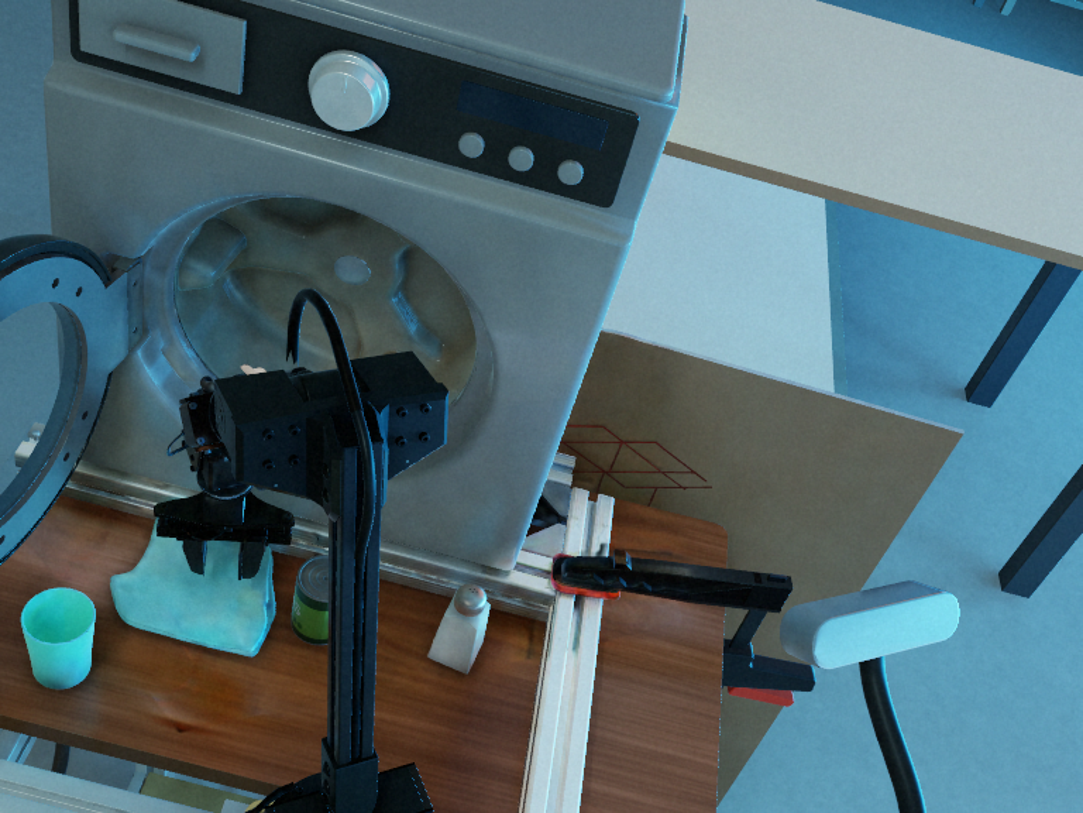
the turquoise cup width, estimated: 1.8 inches
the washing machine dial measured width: 1.9 inches
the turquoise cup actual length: 3.0 inches
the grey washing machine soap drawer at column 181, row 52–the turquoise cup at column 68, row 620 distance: 16.7 inches
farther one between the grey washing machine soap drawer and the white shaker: The white shaker
